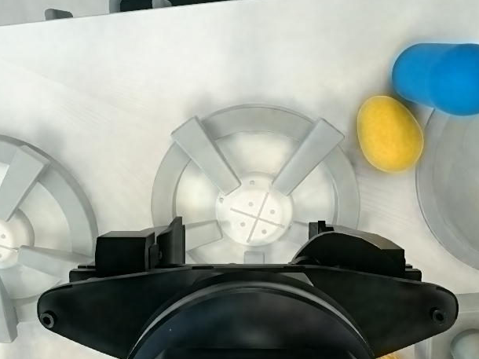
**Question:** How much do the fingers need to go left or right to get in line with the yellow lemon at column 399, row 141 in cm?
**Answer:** 8.1 to the right

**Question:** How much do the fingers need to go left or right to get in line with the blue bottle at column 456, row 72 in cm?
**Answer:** 8.8 to the right

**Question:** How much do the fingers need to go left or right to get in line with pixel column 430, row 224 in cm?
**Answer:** 11.8 to the right

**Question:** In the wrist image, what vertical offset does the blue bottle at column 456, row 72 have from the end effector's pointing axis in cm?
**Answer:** 7.2 up

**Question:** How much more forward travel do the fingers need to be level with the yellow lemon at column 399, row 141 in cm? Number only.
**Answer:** 6.4

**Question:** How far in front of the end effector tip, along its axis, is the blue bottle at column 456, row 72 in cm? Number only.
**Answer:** 1.8

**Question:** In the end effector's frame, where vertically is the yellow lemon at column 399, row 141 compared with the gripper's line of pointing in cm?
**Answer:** 4.6 up

